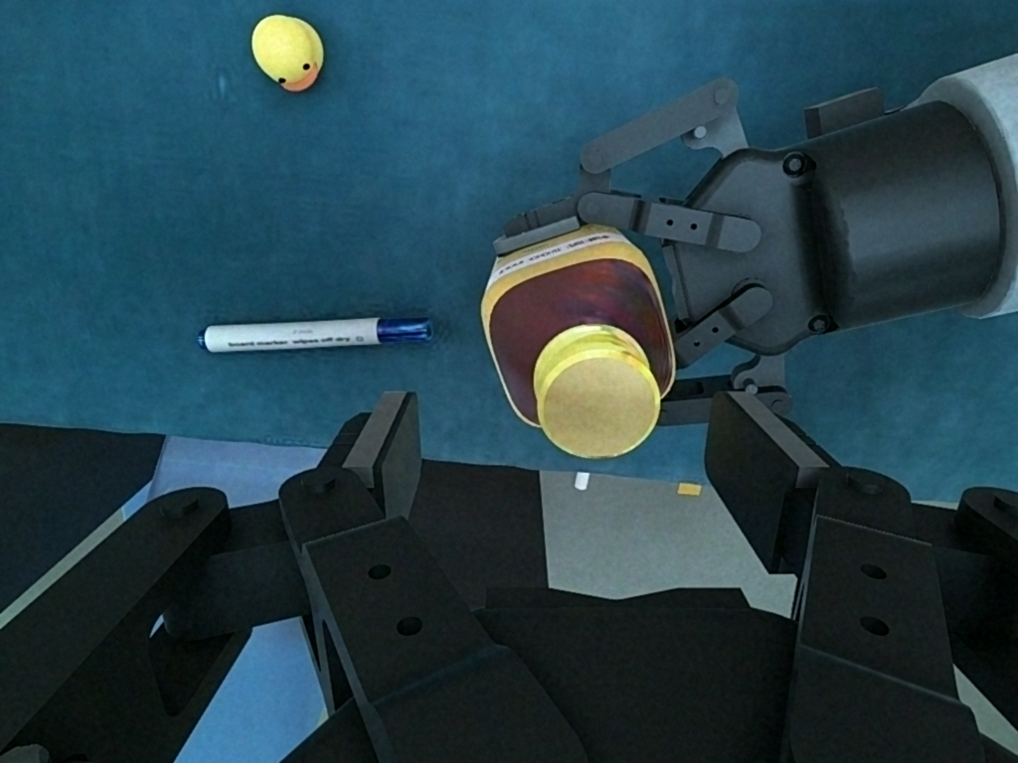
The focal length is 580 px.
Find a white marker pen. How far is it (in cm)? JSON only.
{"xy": [311, 339], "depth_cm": 36.3}
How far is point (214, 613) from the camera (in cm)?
8.4
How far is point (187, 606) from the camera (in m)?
0.08
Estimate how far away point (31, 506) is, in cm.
55.9
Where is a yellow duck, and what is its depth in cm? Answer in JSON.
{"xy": [296, 47], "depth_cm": 29.3}
